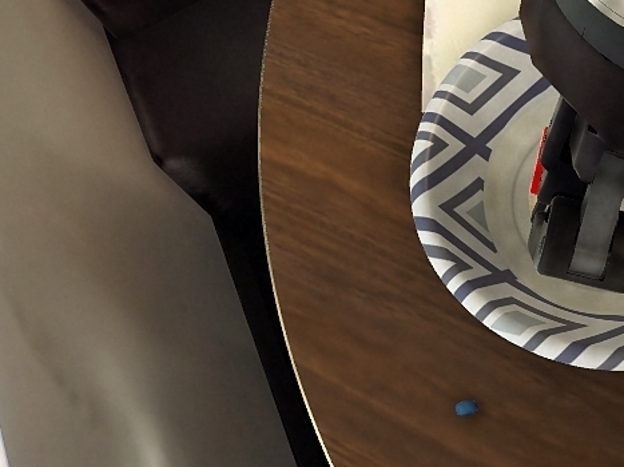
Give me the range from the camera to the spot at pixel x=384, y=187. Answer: 0.399 metres
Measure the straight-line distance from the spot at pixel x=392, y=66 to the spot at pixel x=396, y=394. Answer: 0.154 metres
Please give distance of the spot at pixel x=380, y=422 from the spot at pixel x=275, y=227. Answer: 0.100 metres
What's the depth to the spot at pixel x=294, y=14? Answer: 0.443 metres
